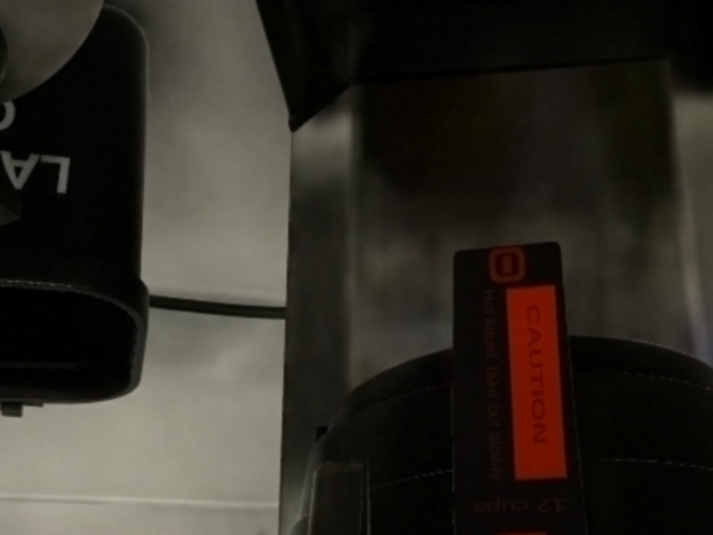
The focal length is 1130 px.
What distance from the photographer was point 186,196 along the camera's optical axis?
2.310 feet

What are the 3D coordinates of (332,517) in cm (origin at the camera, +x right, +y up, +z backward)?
(-0.3, -3.1, -14.0)

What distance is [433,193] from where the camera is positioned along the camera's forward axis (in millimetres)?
497

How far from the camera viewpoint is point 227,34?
1.881 ft

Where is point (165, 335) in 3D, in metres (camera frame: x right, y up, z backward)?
(-0.137, -0.050, -0.817)

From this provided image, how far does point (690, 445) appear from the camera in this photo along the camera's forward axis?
0.27 meters

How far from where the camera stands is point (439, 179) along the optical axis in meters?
0.50

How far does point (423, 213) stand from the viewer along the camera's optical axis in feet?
1.62

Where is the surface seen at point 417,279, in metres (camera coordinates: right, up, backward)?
(0.026, -0.006, -0.478)

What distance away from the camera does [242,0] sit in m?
0.55

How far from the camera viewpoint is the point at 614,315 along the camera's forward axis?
0.46 m

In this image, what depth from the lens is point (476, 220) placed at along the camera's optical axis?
0.49 meters
